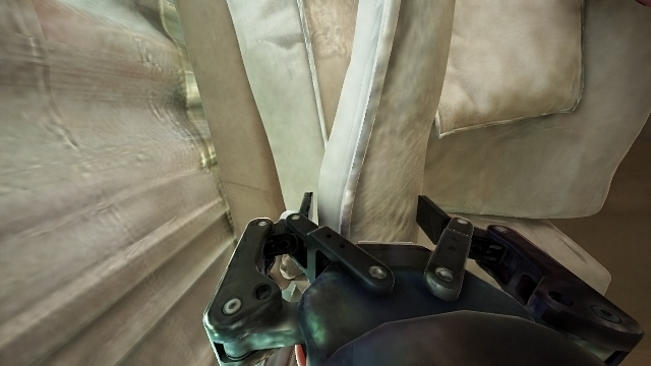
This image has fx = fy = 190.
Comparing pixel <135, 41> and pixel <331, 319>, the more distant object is pixel <135, 41>.
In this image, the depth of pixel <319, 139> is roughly 27.6 cm.
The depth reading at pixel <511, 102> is 36.8 cm.
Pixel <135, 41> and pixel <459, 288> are 46.7 cm apart.
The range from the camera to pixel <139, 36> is 28.5 cm.
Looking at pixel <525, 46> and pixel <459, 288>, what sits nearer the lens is pixel <459, 288>.
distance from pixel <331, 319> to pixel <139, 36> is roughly 44.9 cm
